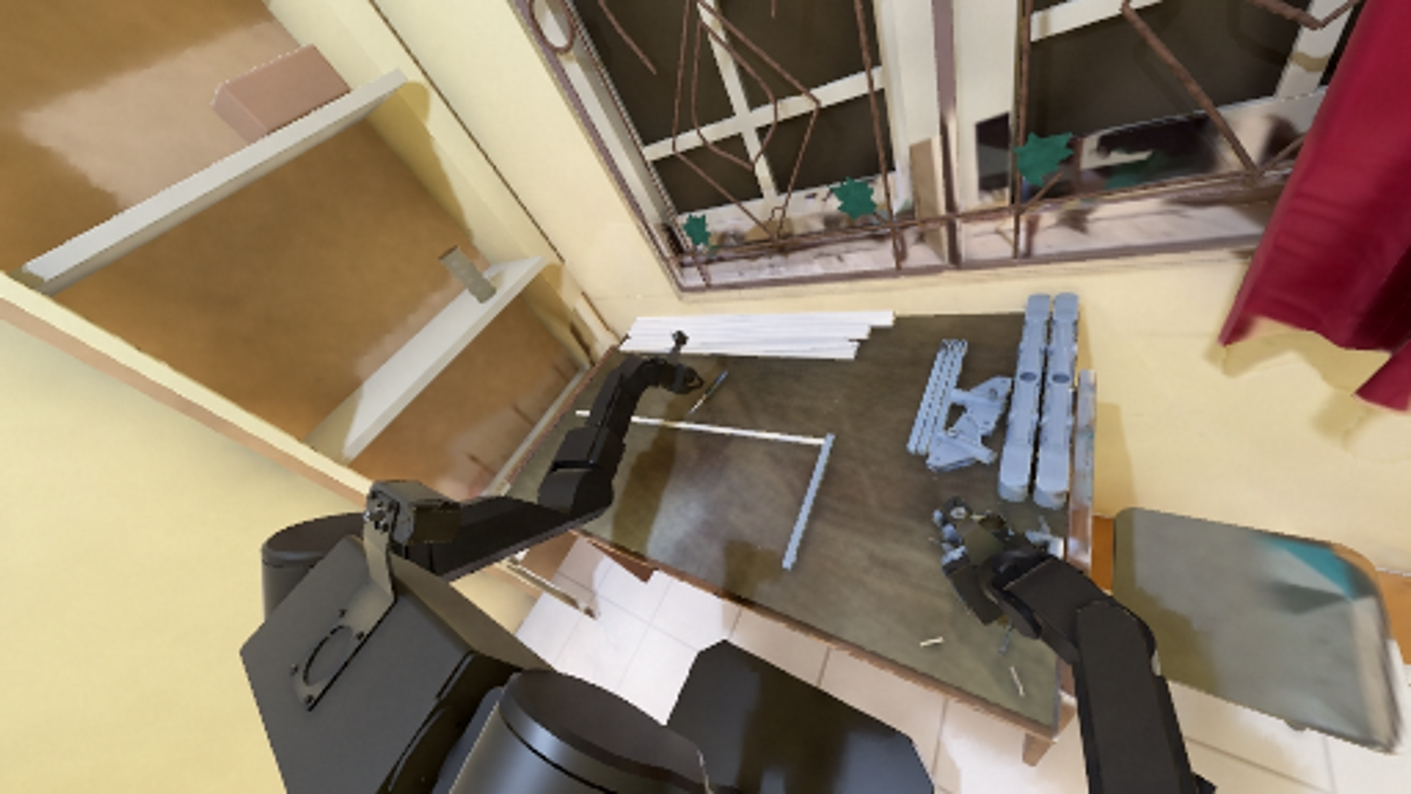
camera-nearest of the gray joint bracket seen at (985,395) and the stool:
the gray joint bracket
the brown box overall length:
0.251 m
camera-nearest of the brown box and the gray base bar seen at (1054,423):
the gray base bar
